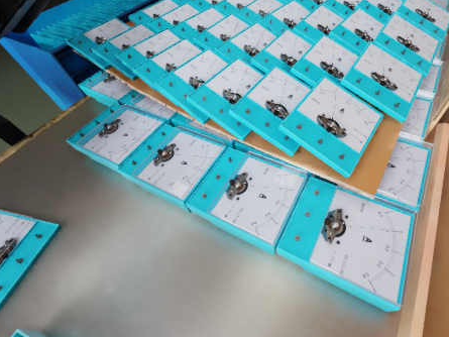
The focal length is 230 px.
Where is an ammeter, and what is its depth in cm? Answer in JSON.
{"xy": [337, 243], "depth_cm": 22.0}
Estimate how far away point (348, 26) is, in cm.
39.8
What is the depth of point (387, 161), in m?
0.266
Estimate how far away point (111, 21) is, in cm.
48.0
